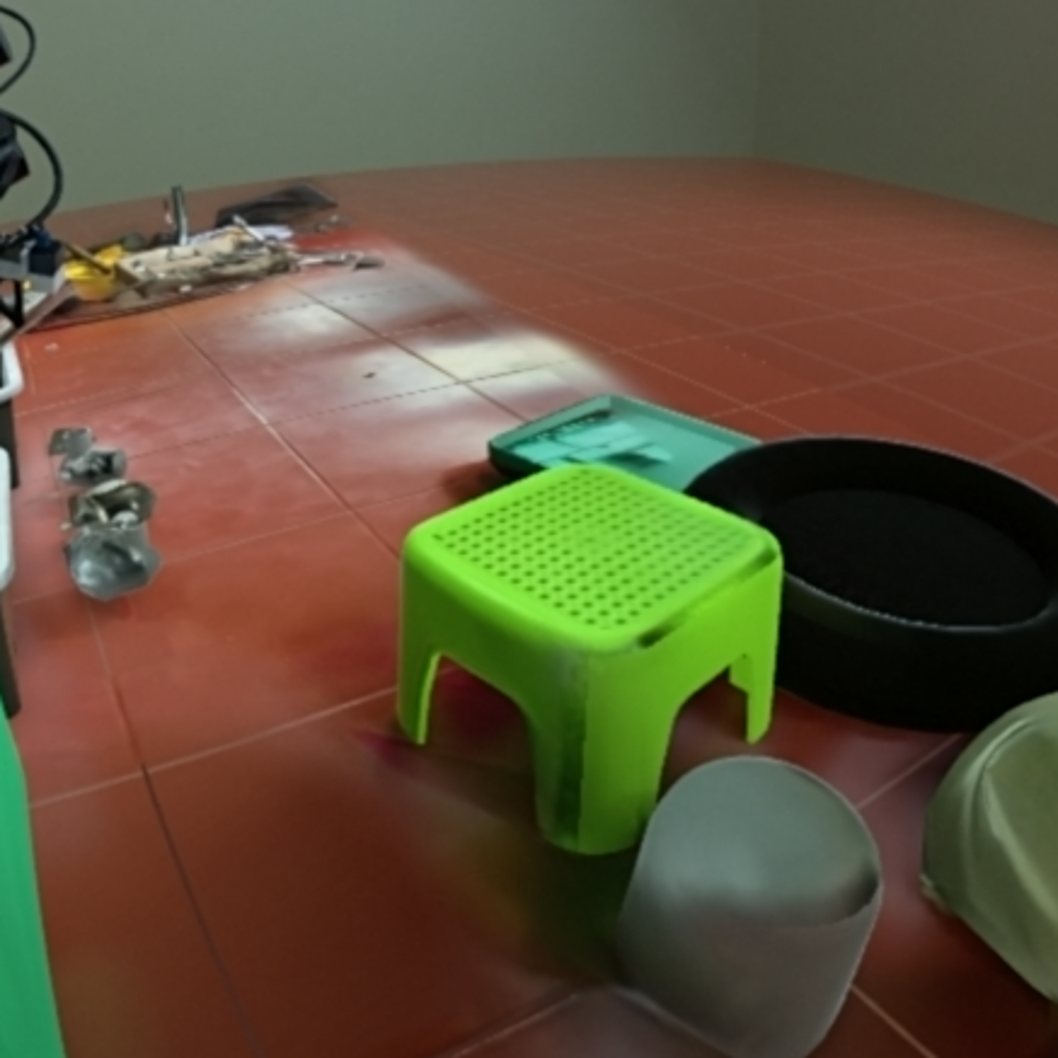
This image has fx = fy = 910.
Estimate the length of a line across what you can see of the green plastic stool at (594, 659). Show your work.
Real span ~ 26.3 cm
Edge pixels: (399, 644), (772, 673)
Span in the image = sqrt((772 - 399)**2 + (673 - 644)**2) = 374 px
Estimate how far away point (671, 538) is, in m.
0.612
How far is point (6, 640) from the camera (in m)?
0.630
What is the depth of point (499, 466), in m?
1.041
